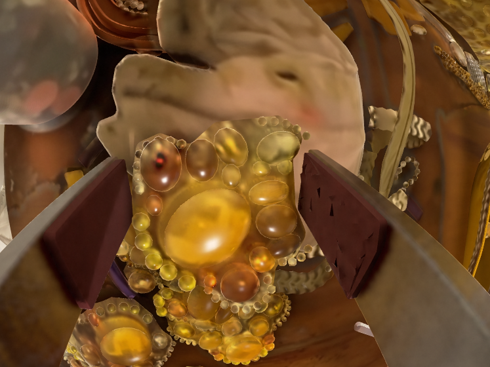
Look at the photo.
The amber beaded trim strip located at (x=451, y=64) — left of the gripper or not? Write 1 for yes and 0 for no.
0
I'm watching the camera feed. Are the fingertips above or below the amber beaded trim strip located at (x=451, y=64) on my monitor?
below
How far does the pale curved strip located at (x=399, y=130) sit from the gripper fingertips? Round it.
around 0.12 meters
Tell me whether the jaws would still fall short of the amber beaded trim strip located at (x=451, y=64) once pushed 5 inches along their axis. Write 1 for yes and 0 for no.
0
